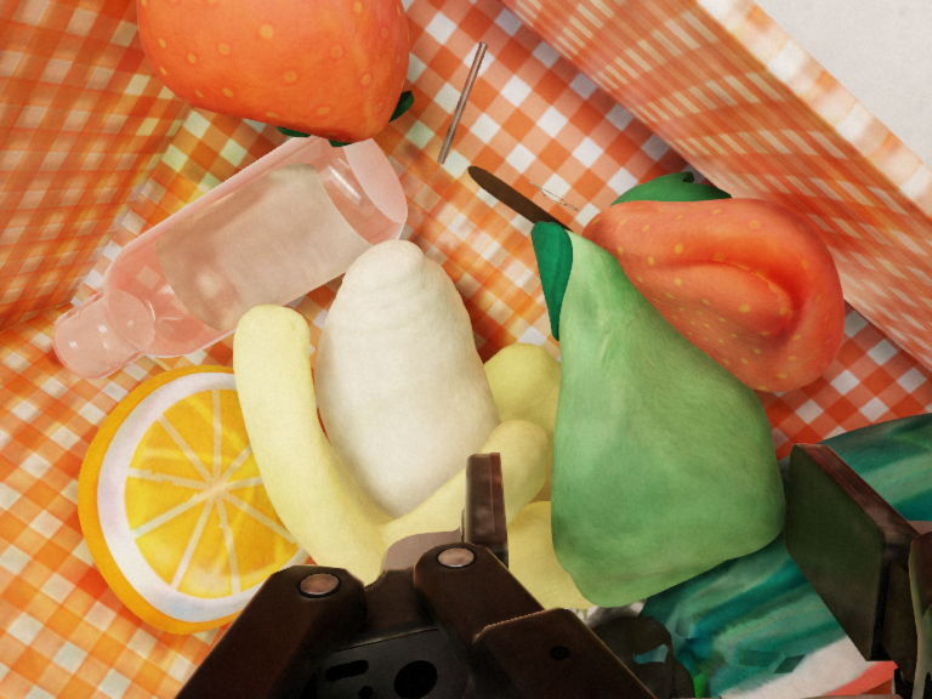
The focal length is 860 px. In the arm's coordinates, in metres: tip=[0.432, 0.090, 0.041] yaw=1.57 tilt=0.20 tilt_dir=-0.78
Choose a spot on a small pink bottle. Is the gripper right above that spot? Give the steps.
Small pink bottle: pixel (294, 229)
Spot straight below the gripper: (630, 379)
Offset right in the picture ≈ -0.072 m
Offset up in the picture ≈ 0.045 m
Picture right, in the arm's axes = (cos(yaw), sin(yaw)) = (cos(1.57), sin(1.57)) = (0.001, 1.000)
Picture up, in the arm's axes = (-sin(yaw), cos(yaw)) = (-1.000, 0.001)
Move = offset right · picture right + offset up · picture up = -0.072 · (0.001, 1.000) + 0.045 · (-1.000, 0.001) = (-0.045, -0.072) m
New position = tip + move = (0.432, 0.090) + (-0.045, -0.072) = (0.387, 0.018) m
Distance to move = √((-0.045)² + (-0.072)²) = 0.085 m
Lined up (within 0.02 m)? 0.085 ≥ 0.02, so no
